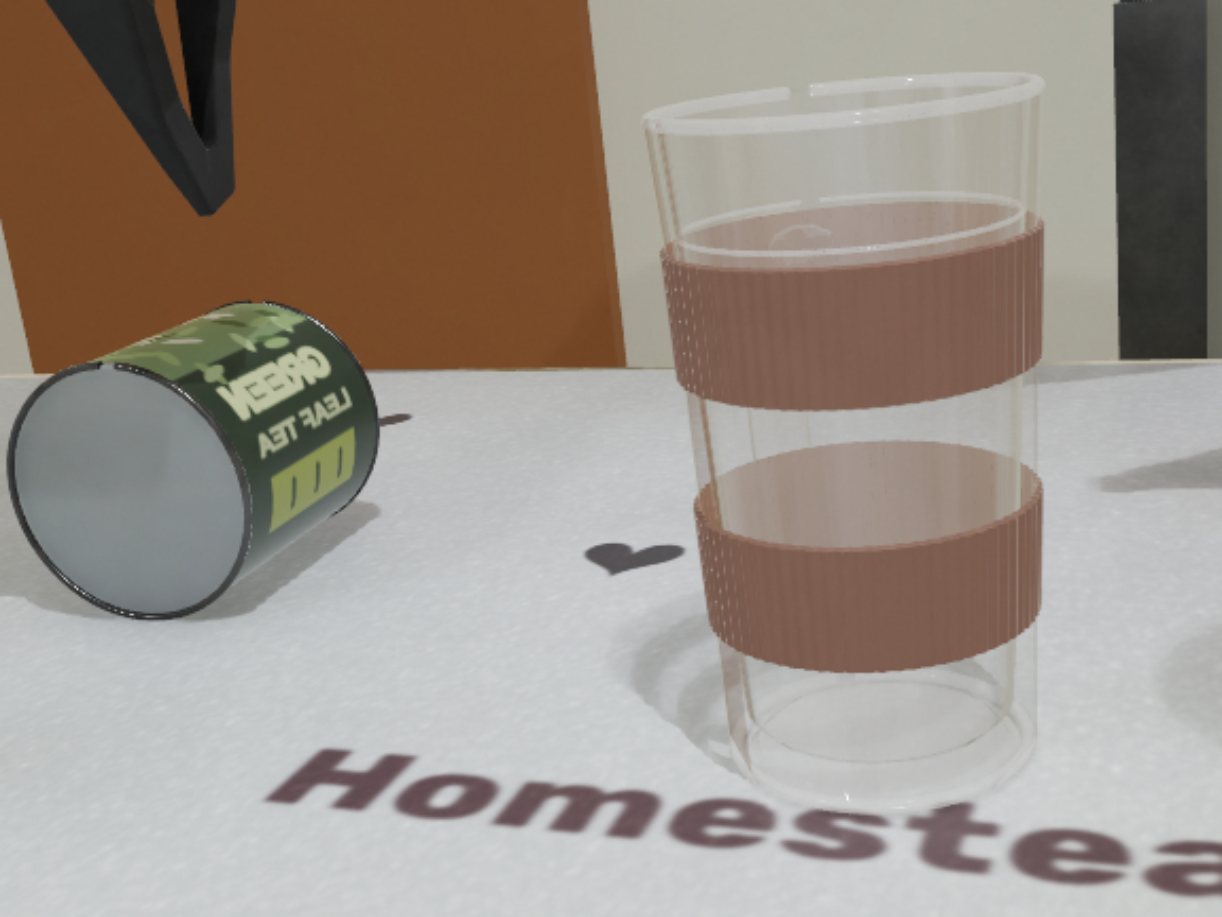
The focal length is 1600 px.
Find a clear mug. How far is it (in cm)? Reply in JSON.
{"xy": [822, 232], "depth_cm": 26.2}
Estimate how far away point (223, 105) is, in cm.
38.6
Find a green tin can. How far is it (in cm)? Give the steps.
Location: (223, 489)
Edge pixels: (23, 534), (373, 392)
Size in pixels = √((373 − 23)² + (534 − 392)²) = 378 px
Physical size ≈ 10.5 cm
Distance from the camera = focal length × physical size ÷ size in pixels = 1600 × 10.5 ÷ 378 = 44.4 cm
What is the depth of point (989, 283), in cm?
26.9
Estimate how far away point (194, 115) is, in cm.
38.5
